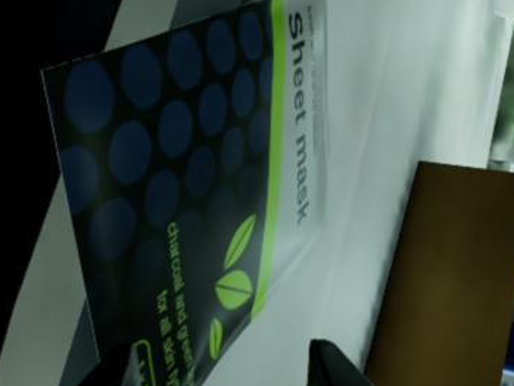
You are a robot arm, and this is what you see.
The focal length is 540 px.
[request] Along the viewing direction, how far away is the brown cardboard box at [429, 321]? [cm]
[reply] 41.4
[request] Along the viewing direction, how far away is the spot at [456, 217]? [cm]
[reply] 44.1
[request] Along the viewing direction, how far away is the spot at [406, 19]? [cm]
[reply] 36.2
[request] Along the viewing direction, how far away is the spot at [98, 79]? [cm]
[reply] 11.9
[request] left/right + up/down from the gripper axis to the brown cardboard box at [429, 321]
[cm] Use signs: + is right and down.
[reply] [16.3, 20.2]
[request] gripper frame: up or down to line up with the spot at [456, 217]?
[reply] down
